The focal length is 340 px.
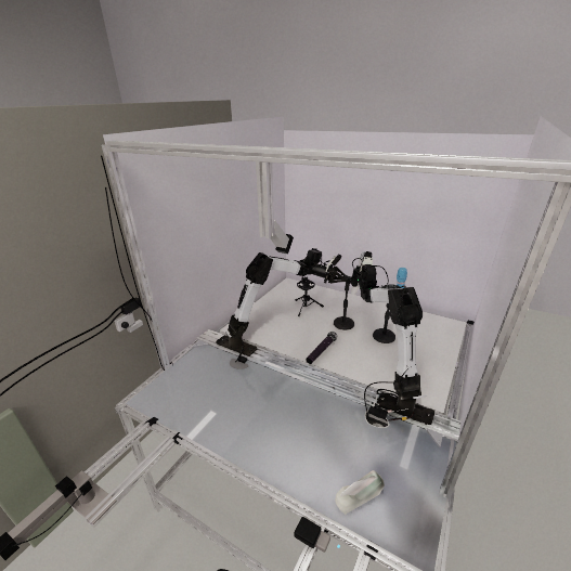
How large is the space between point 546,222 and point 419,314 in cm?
61.8

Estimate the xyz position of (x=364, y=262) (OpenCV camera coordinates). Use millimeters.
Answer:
(354, -100, 1552)

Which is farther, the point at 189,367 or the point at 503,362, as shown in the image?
the point at 189,367

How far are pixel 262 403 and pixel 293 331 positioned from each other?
510mm

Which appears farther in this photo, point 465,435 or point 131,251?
point 131,251

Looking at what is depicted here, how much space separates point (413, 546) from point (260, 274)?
107.1cm

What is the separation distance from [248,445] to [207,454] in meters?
0.144

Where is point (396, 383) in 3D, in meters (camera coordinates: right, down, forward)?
(0.404, 0.358, 1.250)

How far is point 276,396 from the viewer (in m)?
1.385

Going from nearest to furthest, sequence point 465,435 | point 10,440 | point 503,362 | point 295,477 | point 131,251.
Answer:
point 503,362, point 465,435, point 295,477, point 131,251, point 10,440

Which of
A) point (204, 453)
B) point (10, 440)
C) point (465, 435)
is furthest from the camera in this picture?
point (10, 440)

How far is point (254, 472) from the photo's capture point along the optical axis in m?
1.090

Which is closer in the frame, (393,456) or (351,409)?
(393,456)

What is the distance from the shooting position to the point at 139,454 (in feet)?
4.858

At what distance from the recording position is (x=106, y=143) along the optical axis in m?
1.072

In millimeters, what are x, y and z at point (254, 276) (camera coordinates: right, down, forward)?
(-140, -37, 1516)

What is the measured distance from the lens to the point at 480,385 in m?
0.807

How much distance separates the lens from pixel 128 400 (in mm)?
1371

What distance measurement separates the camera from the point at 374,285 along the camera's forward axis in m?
1.474

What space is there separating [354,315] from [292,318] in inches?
13.73

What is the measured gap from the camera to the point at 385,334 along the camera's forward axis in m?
1.710

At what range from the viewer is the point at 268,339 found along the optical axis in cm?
172.0

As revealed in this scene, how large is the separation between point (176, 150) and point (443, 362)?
138.4 cm
